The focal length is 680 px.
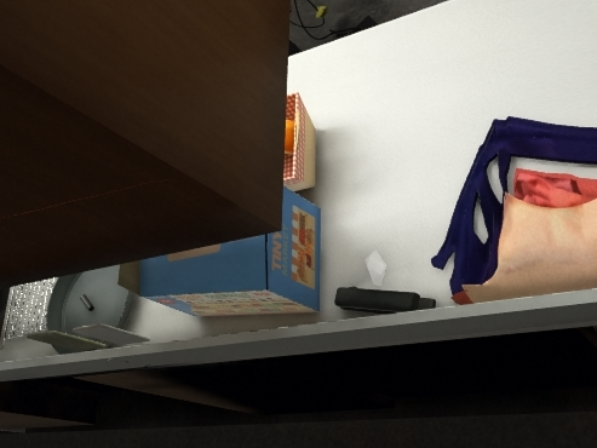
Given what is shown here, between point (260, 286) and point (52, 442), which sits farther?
point (52, 442)

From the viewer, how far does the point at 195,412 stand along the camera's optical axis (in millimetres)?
2386

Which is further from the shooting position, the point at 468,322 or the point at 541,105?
the point at 541,105

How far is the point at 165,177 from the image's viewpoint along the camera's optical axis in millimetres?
572

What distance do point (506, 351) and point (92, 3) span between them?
1.041 meters

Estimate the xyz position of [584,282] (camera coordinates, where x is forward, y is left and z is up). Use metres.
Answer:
(0.943, -0.398, -0.082)

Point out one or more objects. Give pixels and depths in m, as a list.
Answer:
- dark blue cloth (561, 138): 1.064 m

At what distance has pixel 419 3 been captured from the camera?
2.462 metres

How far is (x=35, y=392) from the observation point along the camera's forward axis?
229.7cm

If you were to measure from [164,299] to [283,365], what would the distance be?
342 mm

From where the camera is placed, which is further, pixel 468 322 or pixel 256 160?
pixel 468 322

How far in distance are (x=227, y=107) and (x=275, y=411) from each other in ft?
4.991

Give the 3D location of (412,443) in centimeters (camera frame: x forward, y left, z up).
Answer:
(193.3, -32.4, -62.5)

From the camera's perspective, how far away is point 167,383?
5.183 ft

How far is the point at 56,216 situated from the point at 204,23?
23.2cm

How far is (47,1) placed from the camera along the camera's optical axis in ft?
1.542

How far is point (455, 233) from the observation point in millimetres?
1111

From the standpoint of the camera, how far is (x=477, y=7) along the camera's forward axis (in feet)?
4.095
